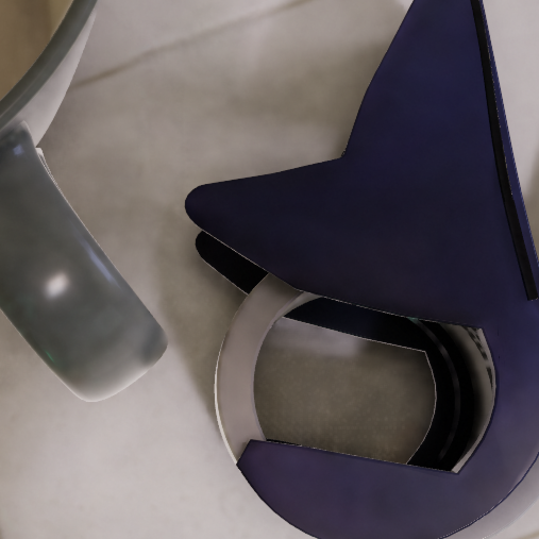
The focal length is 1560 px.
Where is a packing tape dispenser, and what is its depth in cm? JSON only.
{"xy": [386, 218], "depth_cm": 23.2}
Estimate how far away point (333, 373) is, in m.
0.29
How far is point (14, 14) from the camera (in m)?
0.29
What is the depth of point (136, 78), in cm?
29.1
